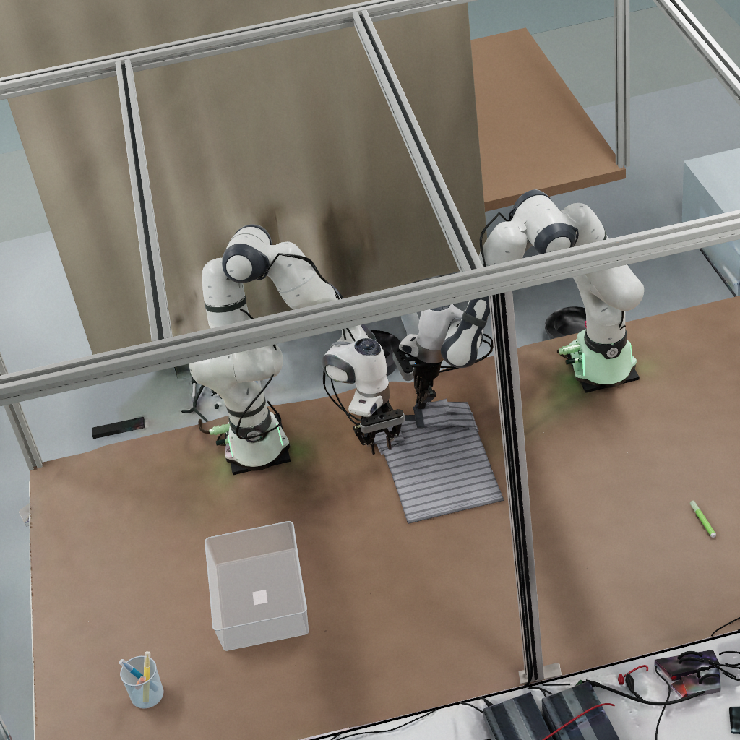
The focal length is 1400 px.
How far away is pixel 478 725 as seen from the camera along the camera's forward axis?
329.7cm

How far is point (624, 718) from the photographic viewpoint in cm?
326.3

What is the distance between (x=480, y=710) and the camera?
10.864 ft

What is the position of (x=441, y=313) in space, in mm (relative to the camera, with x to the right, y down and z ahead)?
(195, -156, 3841)

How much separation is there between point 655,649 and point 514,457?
31.48 inches

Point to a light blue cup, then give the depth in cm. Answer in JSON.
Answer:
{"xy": [150, 695], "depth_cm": 342.4}

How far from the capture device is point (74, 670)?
356.6cm

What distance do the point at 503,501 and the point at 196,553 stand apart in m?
0.848

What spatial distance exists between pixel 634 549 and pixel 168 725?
1264 mm

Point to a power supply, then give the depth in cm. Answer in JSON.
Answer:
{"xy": [566, 710], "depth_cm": 325.2}

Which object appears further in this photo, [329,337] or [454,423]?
[329,337]

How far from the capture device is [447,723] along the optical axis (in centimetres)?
331.4

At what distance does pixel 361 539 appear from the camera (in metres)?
3.784

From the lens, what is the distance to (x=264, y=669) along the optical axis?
3.495 meters

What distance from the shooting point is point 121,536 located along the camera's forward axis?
153.62 inches

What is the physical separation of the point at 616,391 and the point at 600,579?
71.3 cm

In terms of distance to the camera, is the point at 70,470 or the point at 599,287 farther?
the point at 70,470

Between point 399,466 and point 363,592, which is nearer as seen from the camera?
point 363,592

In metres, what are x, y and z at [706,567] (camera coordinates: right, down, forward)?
(0.856, 0.503, 3.565)

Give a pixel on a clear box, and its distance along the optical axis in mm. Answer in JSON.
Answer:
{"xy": [250, 568], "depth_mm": 3750}
